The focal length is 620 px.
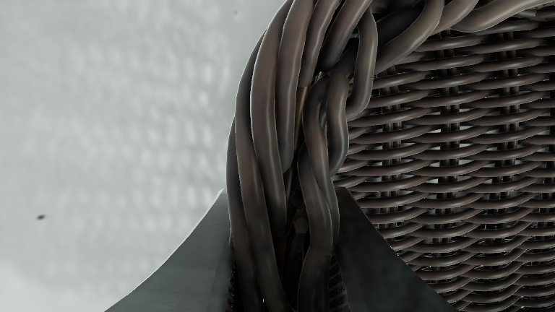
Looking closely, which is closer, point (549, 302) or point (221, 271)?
point (221, 271)

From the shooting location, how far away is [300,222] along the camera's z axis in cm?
9.2

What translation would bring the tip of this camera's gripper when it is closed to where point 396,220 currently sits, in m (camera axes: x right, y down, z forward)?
(0.037, 0.008, 0.071)

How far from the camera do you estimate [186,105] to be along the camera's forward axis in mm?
189

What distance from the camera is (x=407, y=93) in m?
0.19

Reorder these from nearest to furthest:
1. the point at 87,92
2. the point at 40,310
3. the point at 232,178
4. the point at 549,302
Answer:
the point at 232,178
the point at 87,92
the point at 40,310
the point at 549,302

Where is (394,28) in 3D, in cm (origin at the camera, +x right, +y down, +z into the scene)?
(1.6, -1.7, 8.3)

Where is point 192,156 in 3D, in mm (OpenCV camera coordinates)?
(-27, 0, 195)

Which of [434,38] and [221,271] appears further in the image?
[434,38]

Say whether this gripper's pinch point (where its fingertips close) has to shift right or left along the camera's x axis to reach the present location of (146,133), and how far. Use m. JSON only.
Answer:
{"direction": "left", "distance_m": 0.041}

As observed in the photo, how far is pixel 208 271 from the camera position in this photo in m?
0.09

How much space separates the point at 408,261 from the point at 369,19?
0.15 meters

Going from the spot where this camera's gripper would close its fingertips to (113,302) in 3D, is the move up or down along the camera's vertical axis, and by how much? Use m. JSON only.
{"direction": "down", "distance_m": 0.035}

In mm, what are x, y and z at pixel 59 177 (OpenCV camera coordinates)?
(-65, 6, 186)

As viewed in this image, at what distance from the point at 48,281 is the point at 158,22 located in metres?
0.09

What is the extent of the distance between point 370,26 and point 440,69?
4.60 inches

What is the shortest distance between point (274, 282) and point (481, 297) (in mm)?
155

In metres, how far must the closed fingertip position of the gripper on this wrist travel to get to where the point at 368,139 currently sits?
0.07

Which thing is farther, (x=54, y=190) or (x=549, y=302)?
(x=549, y=302)

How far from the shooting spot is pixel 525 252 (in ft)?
0.75

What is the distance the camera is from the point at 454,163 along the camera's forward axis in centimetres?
19.9

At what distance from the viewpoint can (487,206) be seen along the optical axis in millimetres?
206

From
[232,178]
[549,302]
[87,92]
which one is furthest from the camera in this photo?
[549,302]

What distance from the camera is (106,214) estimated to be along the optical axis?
0.19 metres

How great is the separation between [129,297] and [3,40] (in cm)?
11.5

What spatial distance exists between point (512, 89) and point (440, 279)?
0.07 meters

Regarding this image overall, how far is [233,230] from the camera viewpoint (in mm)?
90
